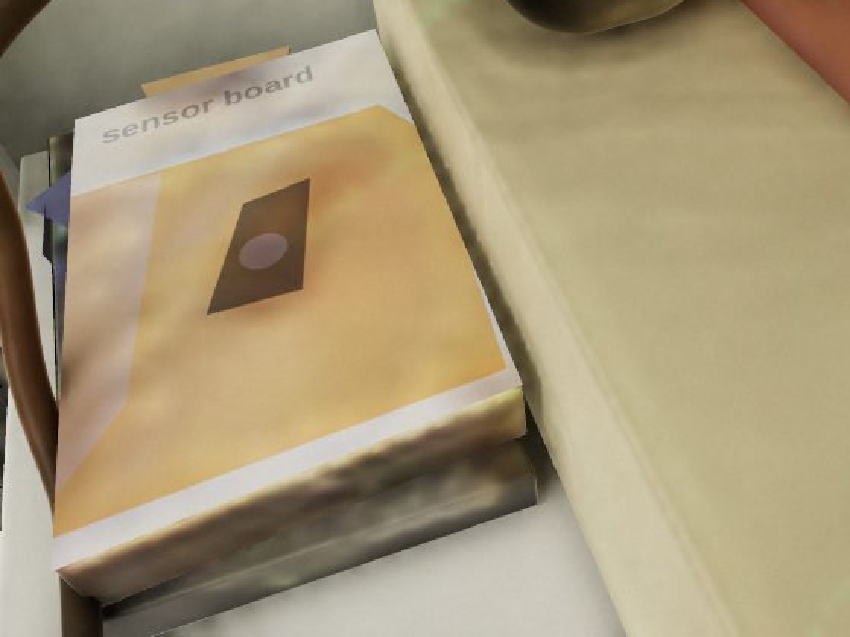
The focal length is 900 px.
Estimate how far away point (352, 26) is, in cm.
28.0
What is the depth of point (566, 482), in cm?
17.5
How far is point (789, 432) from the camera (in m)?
0.12
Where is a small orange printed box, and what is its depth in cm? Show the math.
Pixel: (271, 364)
Edge pixels: (60, 370), (450, 211)
Span in the image = √((450 − 60)² + (370 − 211)²) = 421 px
Real span ≈ 8.5 cm
Depth = focal length × real span / span in the image = 900 × 8.5 / 421 = 18.2 cm
